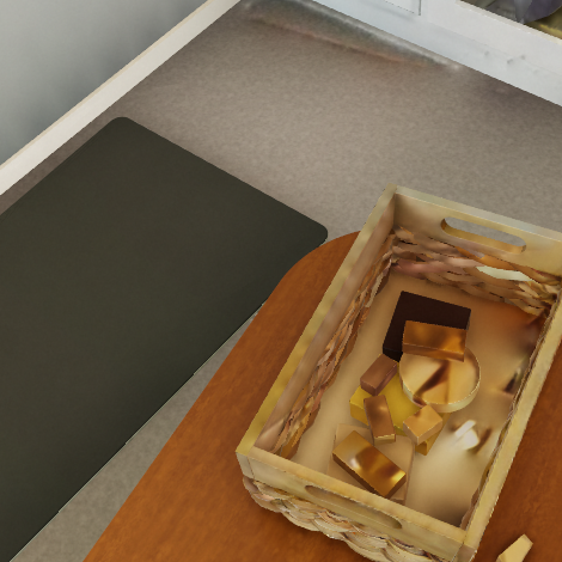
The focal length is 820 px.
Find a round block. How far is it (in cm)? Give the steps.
Position in the image: (456, 389)
Edges: (400, 385), (480, 377)
Size in pixels = √((480 − 400)² + (385 − 377)²) = 80 px
True size ≈ 7.1 cm
Distance from the camera = focal length × true size ÷ size in pixels = 820 × 7.1 ÷ 80 = 72.8 cm
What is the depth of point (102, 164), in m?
2.050
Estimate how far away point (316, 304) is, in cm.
85.1
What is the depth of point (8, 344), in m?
1.790
